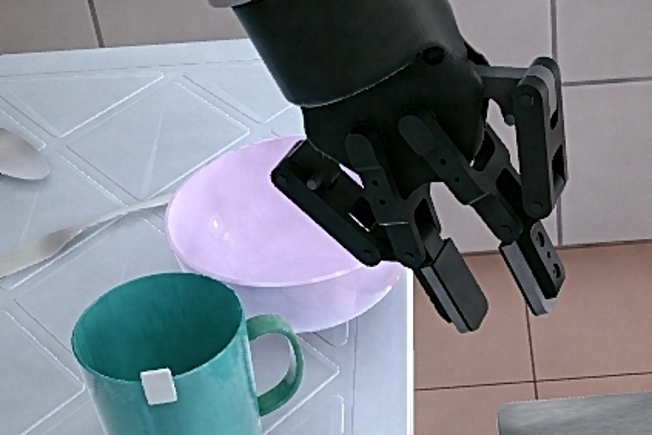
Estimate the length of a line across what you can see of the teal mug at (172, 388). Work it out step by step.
Actual span ≈ 10.6 cm
Edges: (98, 418), (297, 340)
Span in pixels = √((297 - 98)² + (418 - 340)²) = 214 px
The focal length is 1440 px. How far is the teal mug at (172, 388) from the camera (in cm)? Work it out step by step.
Depth = focal length × actual span / span in pixels = 1440 × 10.6 / 214 = 71.3 cm
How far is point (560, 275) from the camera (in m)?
0.604
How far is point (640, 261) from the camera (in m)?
2.154
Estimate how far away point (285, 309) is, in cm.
79.7
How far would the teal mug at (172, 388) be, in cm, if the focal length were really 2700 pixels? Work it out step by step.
Depth = focal length × actual span / span in pixels = 2700 × 10.6 / 214 = 133.7 cm
